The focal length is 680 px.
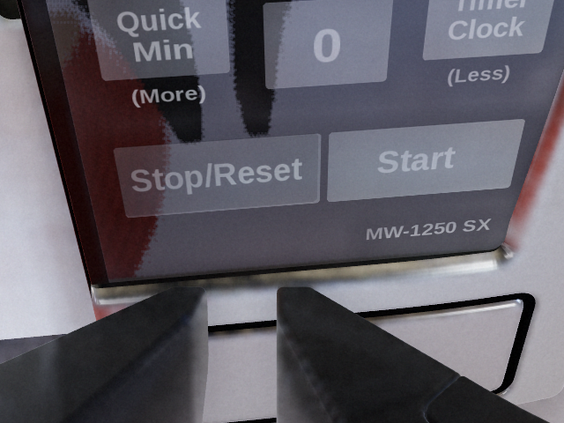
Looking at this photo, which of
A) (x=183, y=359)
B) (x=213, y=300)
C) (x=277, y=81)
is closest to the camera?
(x=183, y=359)

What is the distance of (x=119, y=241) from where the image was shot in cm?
10.3

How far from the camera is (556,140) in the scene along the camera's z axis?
0.322 feet

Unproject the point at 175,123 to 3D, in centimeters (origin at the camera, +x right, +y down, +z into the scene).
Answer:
(-1.4, -1.2, 9.1)

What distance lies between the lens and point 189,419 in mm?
68

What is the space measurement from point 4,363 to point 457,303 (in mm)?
83

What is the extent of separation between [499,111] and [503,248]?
1.05 inches

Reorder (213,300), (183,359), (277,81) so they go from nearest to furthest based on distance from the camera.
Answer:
(183,359) < (277,81) < (213,300)

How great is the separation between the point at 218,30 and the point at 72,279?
0.266 feet

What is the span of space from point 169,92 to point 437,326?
63 mm

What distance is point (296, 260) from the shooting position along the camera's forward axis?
0.109 m

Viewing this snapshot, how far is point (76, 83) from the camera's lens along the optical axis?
0.281ft

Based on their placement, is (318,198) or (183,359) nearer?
(183,359)

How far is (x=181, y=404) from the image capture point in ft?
0.213

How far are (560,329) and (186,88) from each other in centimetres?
8.3

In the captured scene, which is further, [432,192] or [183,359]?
[432,192]

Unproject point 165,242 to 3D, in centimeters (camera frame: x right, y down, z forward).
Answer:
(-1.8, 0.5, 10.4)

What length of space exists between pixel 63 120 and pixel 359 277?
0.052 m

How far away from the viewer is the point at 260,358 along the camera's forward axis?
119 mm

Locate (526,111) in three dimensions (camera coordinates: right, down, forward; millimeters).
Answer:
(35, -14, 96)

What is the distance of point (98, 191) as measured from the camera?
0.097 metres

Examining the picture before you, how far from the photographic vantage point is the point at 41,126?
0.399 ft

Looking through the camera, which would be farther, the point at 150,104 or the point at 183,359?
the point at 150,104
